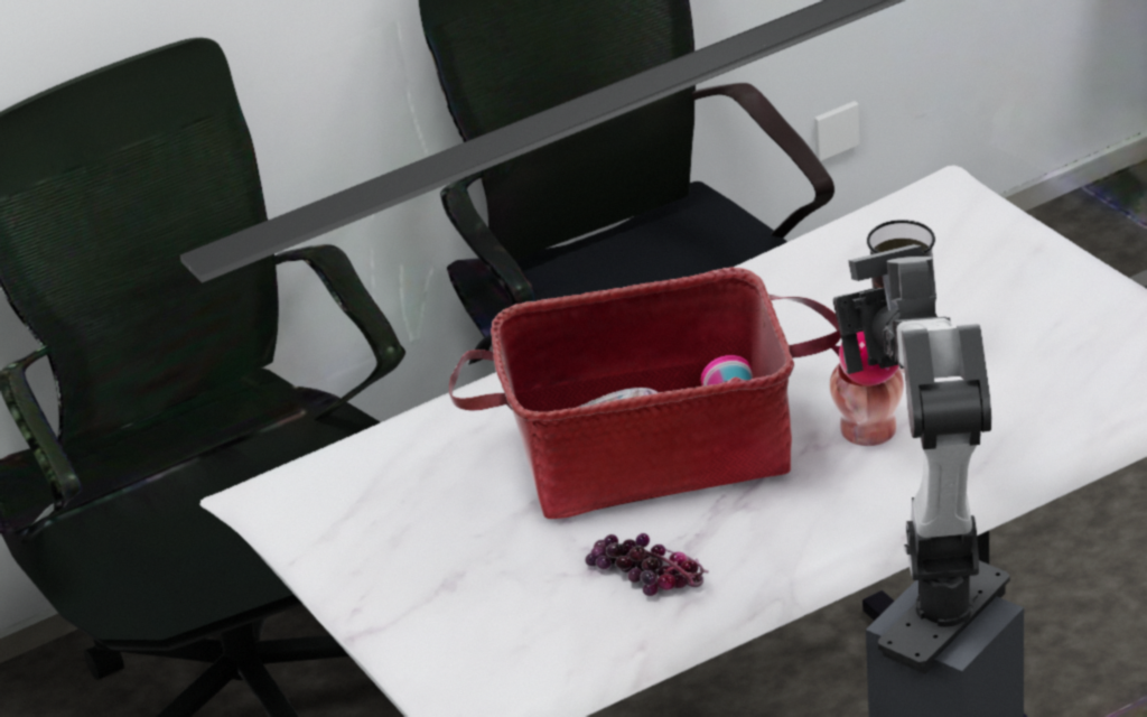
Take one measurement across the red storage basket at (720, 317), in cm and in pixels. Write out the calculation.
Real size ≈ 29.4 cm
Edges: (629, 285), (670, 495)
Size in the image = √((670 − 629)² + (495 − 285)²) = 214 px
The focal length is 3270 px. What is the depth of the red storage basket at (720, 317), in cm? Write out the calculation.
Depth = focal length × real size ÷ size in the image = 3270 × 29.4 ÷ 214 = 449.2 cm
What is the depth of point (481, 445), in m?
4.384
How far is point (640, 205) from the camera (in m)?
5.270
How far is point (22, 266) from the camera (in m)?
4.713
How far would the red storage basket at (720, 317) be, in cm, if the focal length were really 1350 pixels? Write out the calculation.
Depth = focal length × real size ÷ size in the image = 1350 × 29.4 ÷ 214 = 185.5 cm
